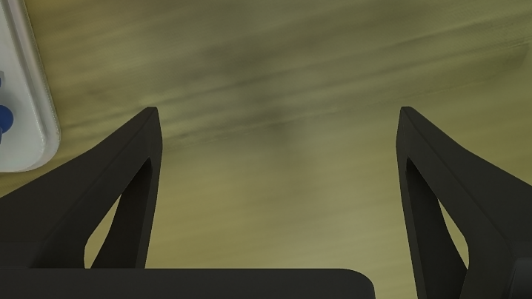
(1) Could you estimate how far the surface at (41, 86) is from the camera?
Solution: 299 mm
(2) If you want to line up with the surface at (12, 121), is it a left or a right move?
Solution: Left
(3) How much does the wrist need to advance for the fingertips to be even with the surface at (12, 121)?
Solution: 97 mm
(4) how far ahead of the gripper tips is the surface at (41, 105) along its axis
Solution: 110 mm
